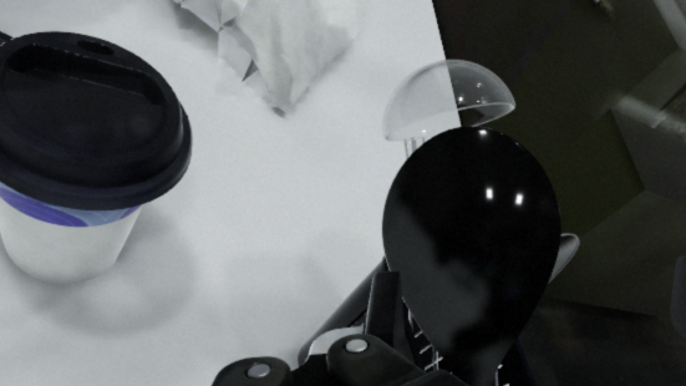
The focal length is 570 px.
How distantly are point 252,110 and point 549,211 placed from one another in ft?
0.98

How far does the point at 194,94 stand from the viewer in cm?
41.9

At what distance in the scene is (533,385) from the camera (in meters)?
0.24

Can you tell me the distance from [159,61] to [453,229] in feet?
1.02

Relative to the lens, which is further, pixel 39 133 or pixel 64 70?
pixel 64 70

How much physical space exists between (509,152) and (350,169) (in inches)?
10.88

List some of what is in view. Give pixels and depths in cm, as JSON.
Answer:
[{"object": "clear spoon", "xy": [435, 112], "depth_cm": 20.4}, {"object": "black spoon", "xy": [466, 199], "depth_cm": 16.7}]

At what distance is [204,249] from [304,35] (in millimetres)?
218

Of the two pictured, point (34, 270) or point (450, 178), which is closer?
point (450, 178)

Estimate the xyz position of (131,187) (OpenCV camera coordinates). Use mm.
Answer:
(-78, -1, 240)

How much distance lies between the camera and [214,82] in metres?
0.43

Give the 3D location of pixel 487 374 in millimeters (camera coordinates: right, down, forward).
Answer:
(52, 65, 195)

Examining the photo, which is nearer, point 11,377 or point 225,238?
point 11,377

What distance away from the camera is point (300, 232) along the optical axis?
1.269 ft

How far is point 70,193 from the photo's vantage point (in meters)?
0.23

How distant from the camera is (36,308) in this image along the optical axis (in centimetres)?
29.6

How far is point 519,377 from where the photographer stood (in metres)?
0.25

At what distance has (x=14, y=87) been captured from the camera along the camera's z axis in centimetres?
23.6
